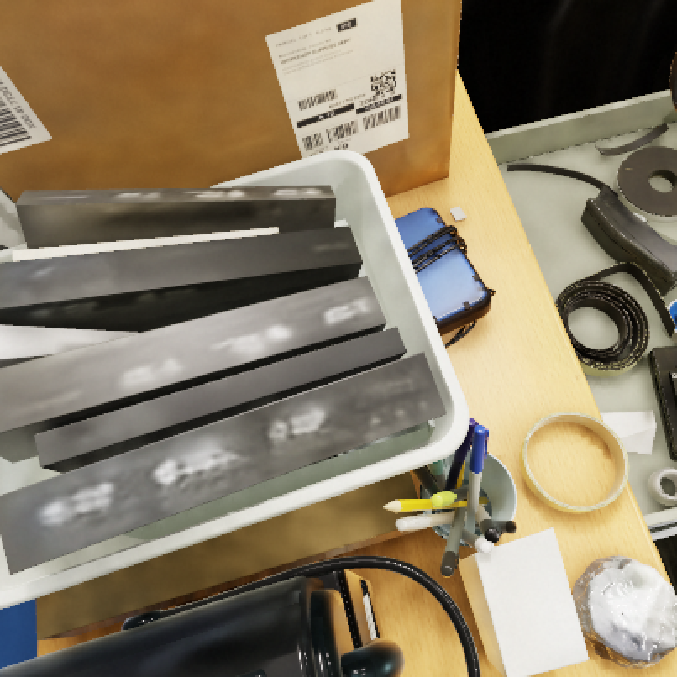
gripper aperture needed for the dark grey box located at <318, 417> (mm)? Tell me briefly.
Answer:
Somewhere near 43 millimeters.
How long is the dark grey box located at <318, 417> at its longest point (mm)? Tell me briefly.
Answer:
It's 266 millimeters long.
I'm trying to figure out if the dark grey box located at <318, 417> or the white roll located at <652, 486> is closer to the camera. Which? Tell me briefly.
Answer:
That would be the dark grey box.
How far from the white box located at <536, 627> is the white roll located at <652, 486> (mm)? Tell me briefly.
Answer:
The distance is about 341 millimeters.
